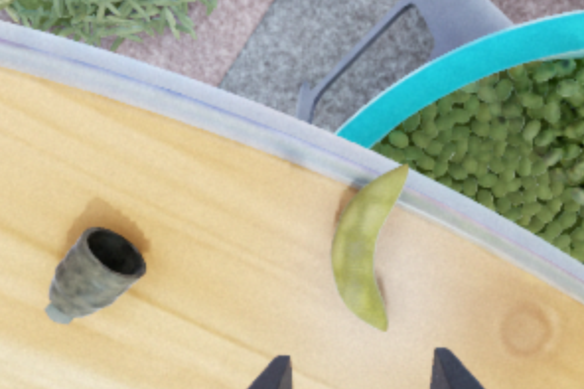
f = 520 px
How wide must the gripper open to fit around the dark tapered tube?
0.018 m

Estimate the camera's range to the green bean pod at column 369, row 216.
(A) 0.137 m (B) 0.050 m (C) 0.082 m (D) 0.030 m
A

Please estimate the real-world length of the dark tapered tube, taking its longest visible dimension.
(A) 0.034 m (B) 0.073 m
A

